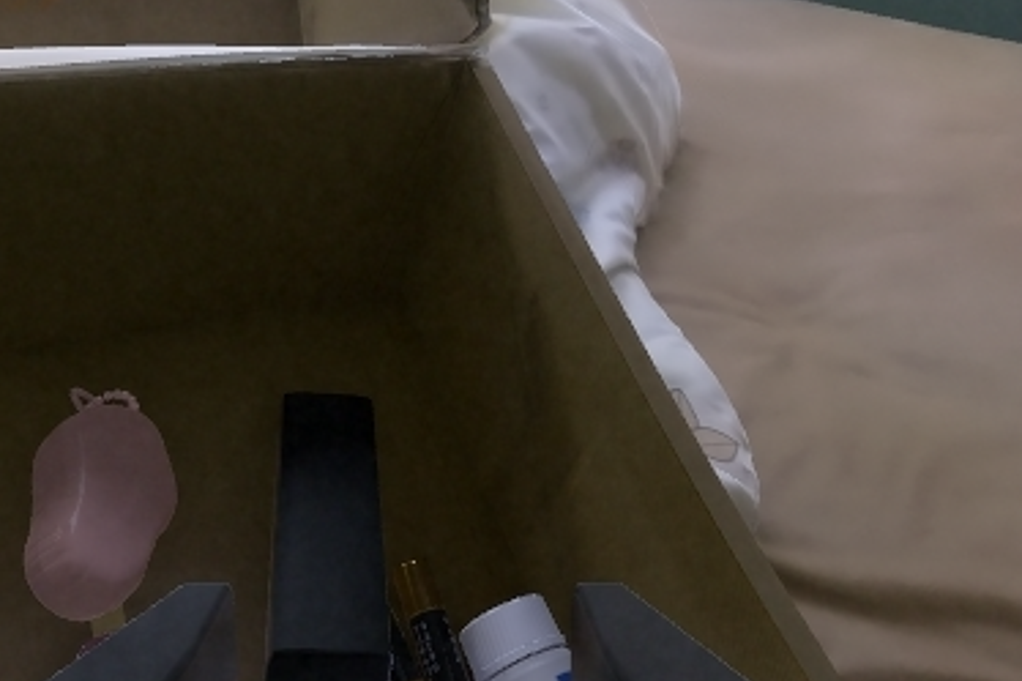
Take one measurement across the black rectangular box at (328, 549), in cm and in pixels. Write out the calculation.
True size ~ 2.7 cm
Edge pixels: (270, 546), (384, 552)
Apparent size = sqrt((384 - 270)**2 + (552 - 546)**2) = 114 px
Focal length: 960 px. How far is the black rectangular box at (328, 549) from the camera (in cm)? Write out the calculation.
Distance from the camera = focal length * true size / apparent size = 960 * 2.7 / 114 = 22.7 cm
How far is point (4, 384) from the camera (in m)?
0.27
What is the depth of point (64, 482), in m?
0.22
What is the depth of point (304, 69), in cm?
23.5
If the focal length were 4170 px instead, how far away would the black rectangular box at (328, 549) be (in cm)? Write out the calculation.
Distance from the camera = focal length * true size / apparent size = 4170 * 2.7 / 114 = 98.8 cm
